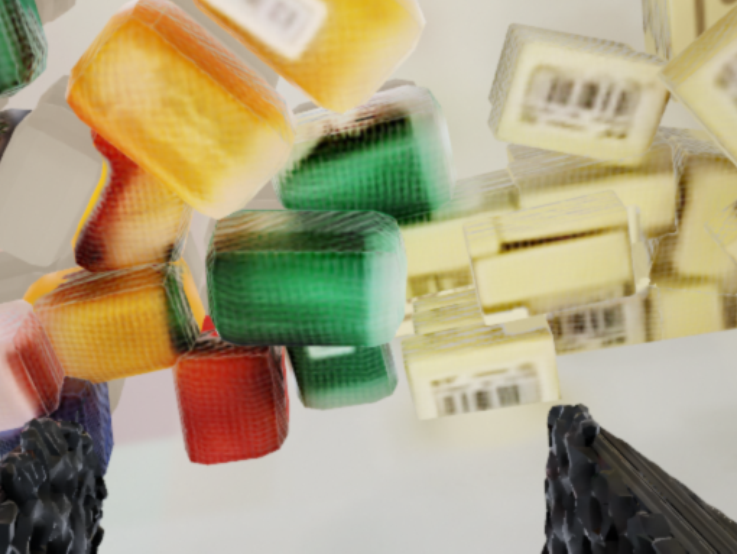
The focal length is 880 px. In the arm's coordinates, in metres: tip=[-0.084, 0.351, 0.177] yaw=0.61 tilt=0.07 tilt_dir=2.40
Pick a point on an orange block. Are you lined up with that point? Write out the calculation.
Orange block: at (223, 126)
Spot straight below the gripper: (319, 163)
Offset right in the picture ≈ -0.016 m
Offset up in the picture ≈ 0.017 m
Picture right, in the arm's axes = (cos(yaw), sin(yaw)) = (cos(0.61), sin(0.61)) = (0.820, 0.573)
Picture up, in the arm's axes = (-sin(yaw), cos(yaw)) = (-0.573, 0.820)
Move = offset right * picture right + offset up * picture up = -0.016 * (0.820, 0.573) + 0.017 * (-0.573, 0.820) = (-0.023, 0.005) m
New position = tip + move = (-0.084, 0.351) + (-0.023, 0.005) = (-0.107, 0.356) m
Length of the move = sqrt((-0.023)^2 + 0.005^2) = 0.024 m
Lined up (within 0.02 m)? 0.024 >= 0.02, so no
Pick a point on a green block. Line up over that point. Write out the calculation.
Green block: at (347, 262)
Spot straight below the gripper: (319, 163)
Offset right in the picture ≈ 0.005 m
Offset up in the picture ≈ -0.008 m
Picture right, in the arm's axes = (cos(yaw), sin(yaw)) = (cos(0.61), sin(0.61)) = (0.820, 0.573)
Picture up, in the arm's axes = (-sin(yaw), cos(yaw)) = (-0.573, 0.820)
Move = offset right * picture right + offset up * picture up = 0.005 * (0.820, 0.573) + (-0.008) * (-0.573, 0.820) = (0.009, -0.004) m
New position = tip + move = (-0.084, 0.351) + (0.009, -0.004) = (-0.075, 0.347) m
Length of the move = sqrt(0.009^2 + (-0.004)^2) = 0.010 m
Lined up already (within 0.02 m)? 0.010 < 0.02, so yes
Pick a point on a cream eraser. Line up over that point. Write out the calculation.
Cream eraser: at (435, 371)
Spot straight below the gripper: (319, 163)
Offset right in the picture ≈ 0.024 m
Offset up in the picture ≈ -0.045 m
Picture right, in the arm's axes = (cos(yaw), sin(yaw)) = (cos(0.61), sin(0.61)) = (0.820, 0.573)
Picture up, in the arm's axes = (-sin(yaw), cos(yaw)) = (-0.573, 0.820)
Move = offset right * picture right + offset up * picture up = 0.024 * (0.820, 0.573) + (-0.045) * (-0.573, 0.820) = (0.045, -0.023) m
New position = tip + move = (-0.084, 0.351) + (0.045, -0.023) = (-0.039, 0.328) m
Length of the move = sqrt(0.045^2 + (-0.023)^2) = 0.051 m
Lined up already (within 0.02 m)? 0.051 >= 0.02, so no
